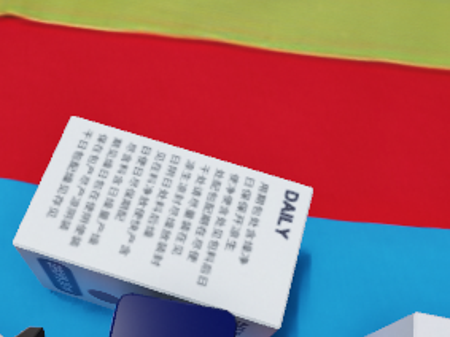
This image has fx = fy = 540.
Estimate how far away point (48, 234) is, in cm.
13.2
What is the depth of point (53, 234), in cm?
13.2
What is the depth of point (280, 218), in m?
0.14
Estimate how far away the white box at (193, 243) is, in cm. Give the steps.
True size ≈ 6.7 cm
Edge pixels: (35, 195), (292, 274)
Size in the image = √((292 − 35)² + (274 − 195)²) = 269 px
Distance = focal length × true size / size in the image = 540 × 6.7 / 269 = 13.4 cm
